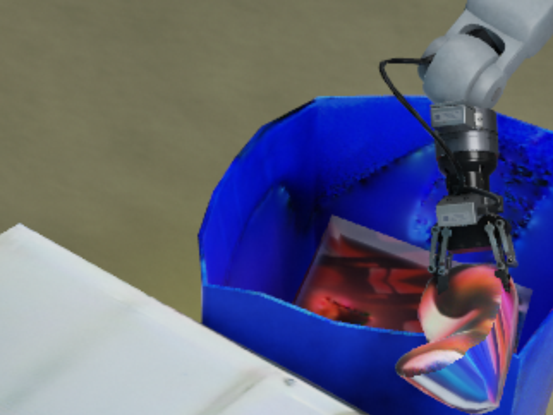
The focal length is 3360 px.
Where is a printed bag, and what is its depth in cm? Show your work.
Location: (454, 321)
Endpoints: (417, 315), (513, 350)
Apparent span = sqrt((513 - 417)^2 + (350 - 315)^2) = 102 px
Real span ≈ 12.3 cm
Depth = focal length * real span / apparent span = 3360 * 12.3 / 102 = 405.2 cm
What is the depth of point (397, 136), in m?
4.530
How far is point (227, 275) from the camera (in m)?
4.332
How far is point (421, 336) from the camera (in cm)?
405.9
